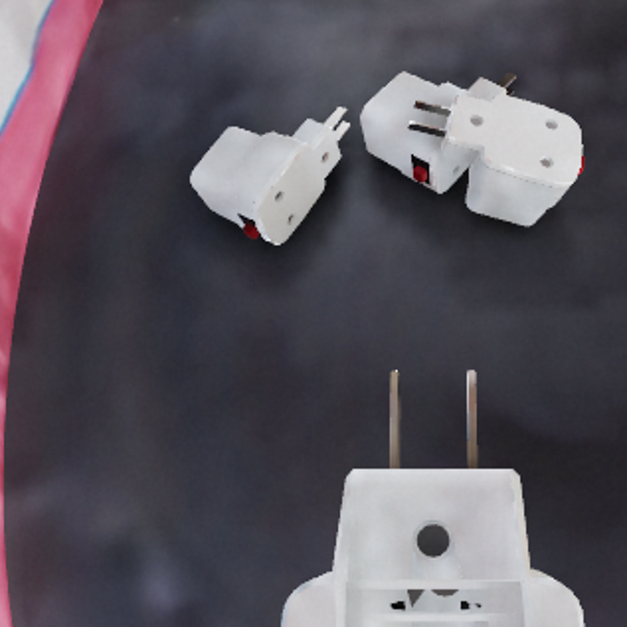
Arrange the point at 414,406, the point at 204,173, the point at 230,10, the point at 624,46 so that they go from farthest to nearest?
the point at 230,10
the point at 624,46
the point at 204,173
the point at 414,406

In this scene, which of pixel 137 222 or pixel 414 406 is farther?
pixel 137 222

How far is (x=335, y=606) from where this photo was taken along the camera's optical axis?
68 mm

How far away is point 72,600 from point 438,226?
27.2cm

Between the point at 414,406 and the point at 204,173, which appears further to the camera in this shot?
the point at 204,173

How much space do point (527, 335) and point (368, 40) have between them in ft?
0.705

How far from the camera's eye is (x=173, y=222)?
0.322 m

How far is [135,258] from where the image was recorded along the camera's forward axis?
0.320 metres

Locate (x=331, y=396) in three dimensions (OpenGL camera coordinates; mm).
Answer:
(8, -39, -266)

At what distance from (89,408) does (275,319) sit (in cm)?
11.3

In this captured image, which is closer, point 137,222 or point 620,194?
point 620,194

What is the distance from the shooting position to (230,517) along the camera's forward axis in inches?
10.18

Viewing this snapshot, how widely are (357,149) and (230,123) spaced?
0.082 m

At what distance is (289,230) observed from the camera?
0.295 metres

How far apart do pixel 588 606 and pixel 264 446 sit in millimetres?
168

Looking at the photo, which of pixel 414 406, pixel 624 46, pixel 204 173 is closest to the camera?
pixel 414 406

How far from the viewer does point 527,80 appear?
0.307 meters

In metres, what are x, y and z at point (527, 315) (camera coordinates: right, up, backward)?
(0.100, 0.001, -0.259)

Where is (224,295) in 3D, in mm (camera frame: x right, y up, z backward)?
(-46, 10, -298)

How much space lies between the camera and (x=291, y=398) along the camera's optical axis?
10.66 inches

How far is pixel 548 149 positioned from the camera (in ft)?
0.759

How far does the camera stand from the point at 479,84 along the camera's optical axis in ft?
0.886

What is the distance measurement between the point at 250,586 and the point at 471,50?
322mm
